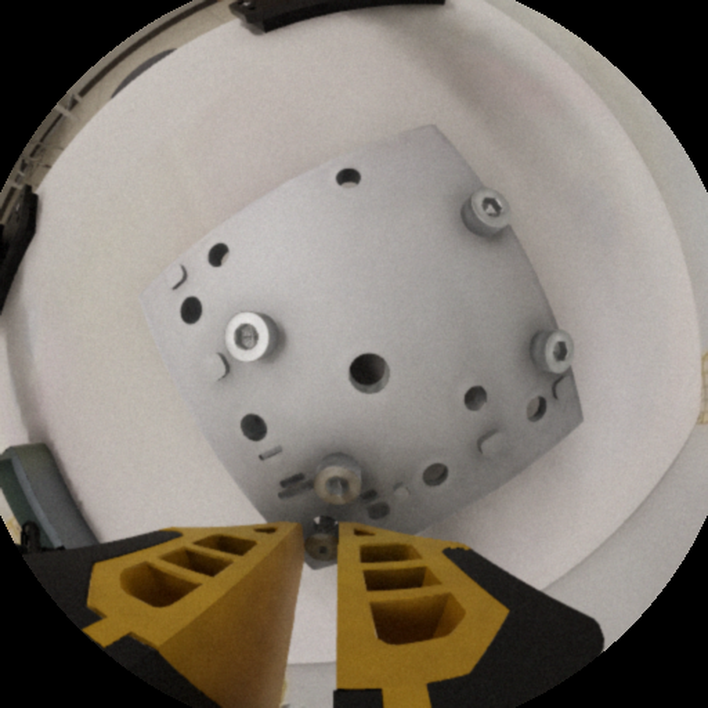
**Question:** Camera-to-grey metal mounting plate at <450, 284> range?
**Answer:** Around 0.07 metres.

**Question:** For this image, determine the depth of the silver screw at <322, 542>.
**Answer:** I'd estimate 0.06 metres.

**Question:** Quick one: how much further out is the surface at <357, 360> than the surface at <501, 452>?
**Answer:** 0.04 metres more distance.

